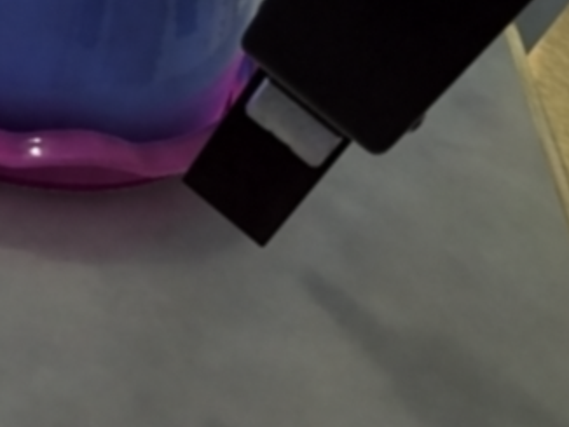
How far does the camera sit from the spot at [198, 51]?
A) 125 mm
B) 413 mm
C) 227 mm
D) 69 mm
C) 227 mm
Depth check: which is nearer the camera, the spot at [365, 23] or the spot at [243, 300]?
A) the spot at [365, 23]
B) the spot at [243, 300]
A) the spot at [365, 23]
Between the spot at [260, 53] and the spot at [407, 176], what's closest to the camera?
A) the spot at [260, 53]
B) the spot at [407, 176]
A) the spot at [260, 53]
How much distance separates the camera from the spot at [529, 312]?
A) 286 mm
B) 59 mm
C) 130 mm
A) 286 mm
